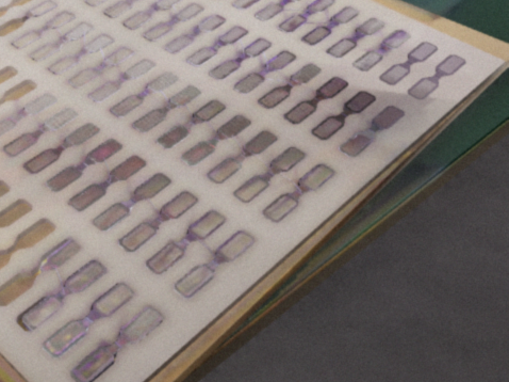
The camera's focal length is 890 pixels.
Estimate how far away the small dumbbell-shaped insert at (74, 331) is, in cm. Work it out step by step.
Actual span ≈ 1.8 cm
Edges: (48, 353), (89, 319)
Apparent span = √((89 - 48)² + (353 - 319)²) = 53 px
Distance = focal length × actual span / apparent span = 890 × 1.8 / 53 = 30.2 cm
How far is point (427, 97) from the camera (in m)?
0.385
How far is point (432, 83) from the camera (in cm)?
39.2
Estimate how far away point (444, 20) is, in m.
0.431
